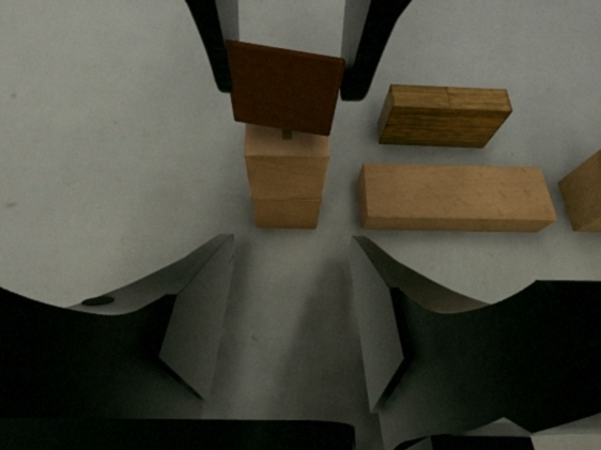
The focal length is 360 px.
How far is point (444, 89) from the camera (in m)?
0.180
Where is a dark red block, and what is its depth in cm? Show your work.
Position in the image: (309, 83)
Edge pixels: (232, 80), (337, 97)
Size in the image = sqrt((337 - 232)^2 + (97 - 80)^2) = 106 px
Physical size: about 2.8 cm
Depth = focal length * physical size / size in the image = 360 * 2.8 / 106 = 9.5 cm
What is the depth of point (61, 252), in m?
0.170
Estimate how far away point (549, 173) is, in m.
0.198
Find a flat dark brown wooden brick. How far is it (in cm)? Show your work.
Position in the image: (445, 106)
Edge pixels: (380, 114), (506, 119)
Size in the image = sqrt((506 - 380)^2 + (119 - 114)^2) = 126 px
Physical size: about 6.2 cm
Depth = focal length * physical size / size in the image = 360 * 6.2 / 126 = 17.7 cm
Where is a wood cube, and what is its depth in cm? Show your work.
Position in the image: (287, 212)
Edge pixels: (253, 212), (319, 213)
Size in the image = sqrt((319 - 253)^2 + (213 - 212)^2) = 66 px
Physical size: about 3.0 cm
Depth = focal length * physical size / size in the image = 360 * 3.0 / 66 = 16.4 cm
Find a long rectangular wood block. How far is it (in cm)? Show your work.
Position in the image: (444, 191)
Edge pixels: (358, 196), (550, 199)
Size in the image = sqrt((550 - 358)^2 + (199 - 196)^2) = 192 px
Physical size: about 9.2 cm
Depth = focal length * physical size / size in the image = 360 * 9.2 / 192 = 17.2 cm
